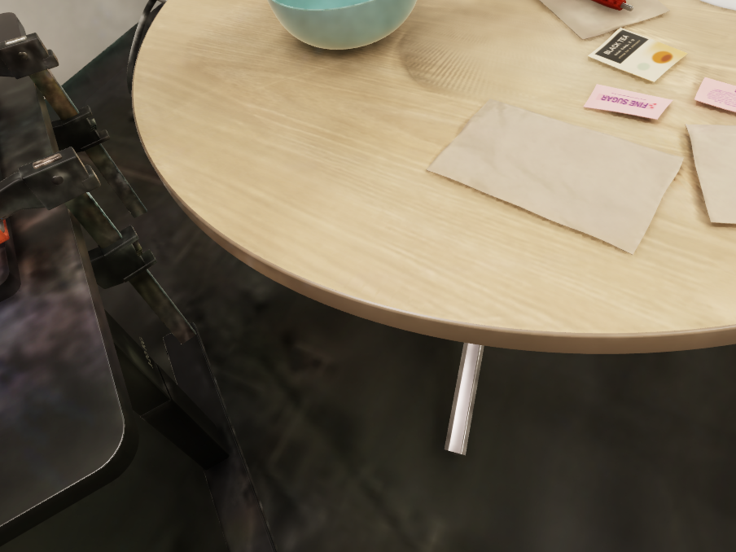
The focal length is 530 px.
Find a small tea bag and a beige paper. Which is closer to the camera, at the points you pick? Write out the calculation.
Small tea bag: at (638, 54), depth ≈ 48.9 cm
Beige paper: at (523, 168), depth ≈ 42.5 cm
Compare the depths: 42.5 < 48.9
Answer: beige paper
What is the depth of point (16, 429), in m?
0.29
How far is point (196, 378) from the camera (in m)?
1.06
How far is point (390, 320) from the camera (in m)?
0.38
